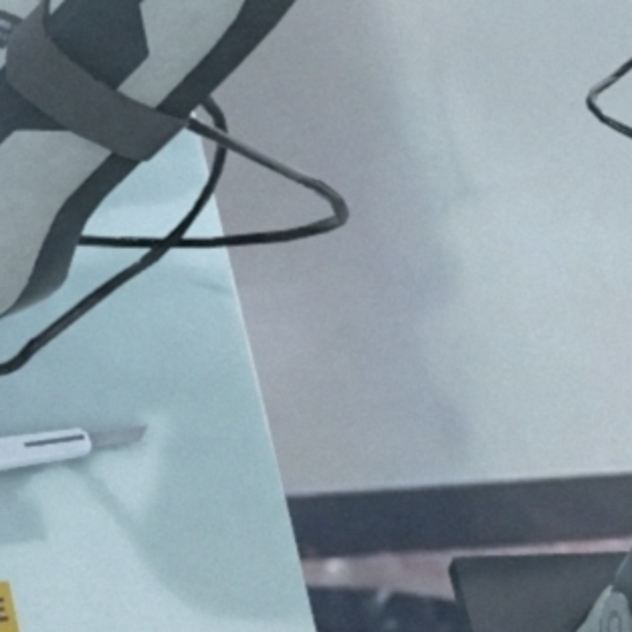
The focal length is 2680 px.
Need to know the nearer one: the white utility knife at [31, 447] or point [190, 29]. Point [190, 29]
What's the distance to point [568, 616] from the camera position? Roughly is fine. 1.4 metres
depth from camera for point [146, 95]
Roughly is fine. 0.9 metres
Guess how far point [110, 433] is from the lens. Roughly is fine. 1.4 metres
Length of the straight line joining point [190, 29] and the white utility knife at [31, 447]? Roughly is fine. 0.5 metres
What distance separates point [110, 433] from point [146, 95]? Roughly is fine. 0.5 metres
